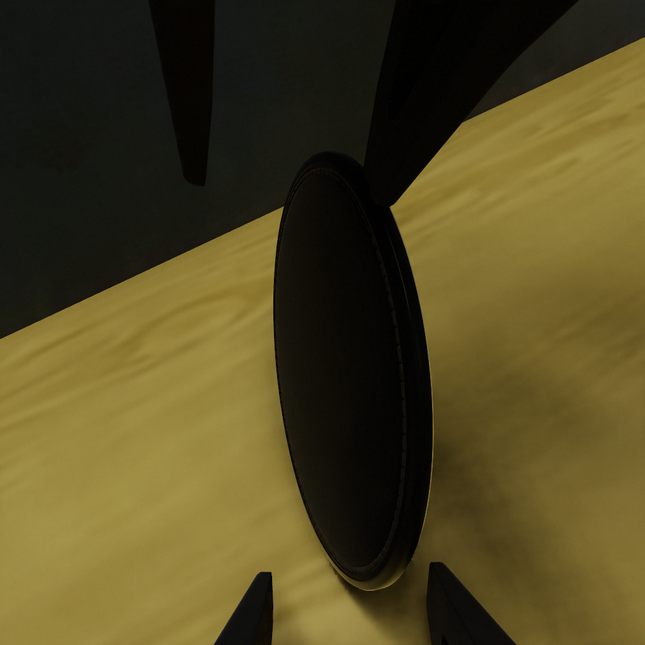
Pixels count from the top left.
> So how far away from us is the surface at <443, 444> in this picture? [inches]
The camera is 7.0 inches from the surface at <443, 444>.
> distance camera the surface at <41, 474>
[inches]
That's 8.0 inches.
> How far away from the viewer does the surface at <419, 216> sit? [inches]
Estimated at 11.4 inches.
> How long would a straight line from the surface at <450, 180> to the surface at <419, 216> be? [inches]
My estimate is 1.7 inches.
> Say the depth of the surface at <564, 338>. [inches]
8.0 inches.
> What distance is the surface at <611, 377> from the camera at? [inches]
Somewhere near 7.3 inches.
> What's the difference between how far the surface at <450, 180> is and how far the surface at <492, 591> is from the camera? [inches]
Roughly 6.8 inches.
